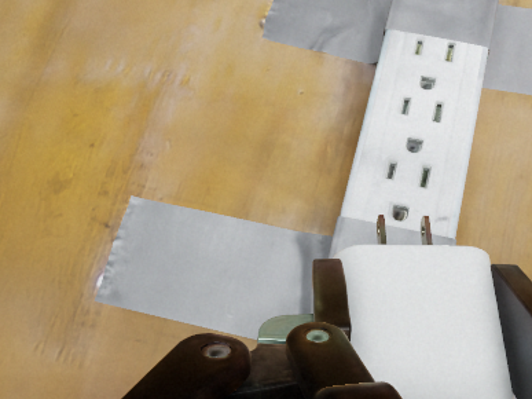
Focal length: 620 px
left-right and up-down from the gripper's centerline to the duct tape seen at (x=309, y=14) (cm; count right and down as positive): [-2.3, -6.5]
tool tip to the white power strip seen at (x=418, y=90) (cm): 10.7
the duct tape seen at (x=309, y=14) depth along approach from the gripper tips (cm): 16.3
